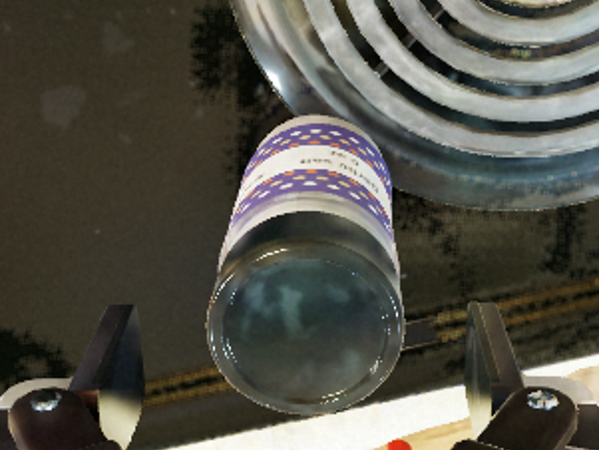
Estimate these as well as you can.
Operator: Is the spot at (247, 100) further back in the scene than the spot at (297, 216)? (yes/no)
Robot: yes
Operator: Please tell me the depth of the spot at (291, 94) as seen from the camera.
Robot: 31.0 centimetres
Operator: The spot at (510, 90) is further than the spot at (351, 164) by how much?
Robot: 6.5 centimetres
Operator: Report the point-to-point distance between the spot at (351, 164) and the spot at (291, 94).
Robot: 4.8 centimetres
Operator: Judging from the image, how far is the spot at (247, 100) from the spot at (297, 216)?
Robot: 9.7 centimetres
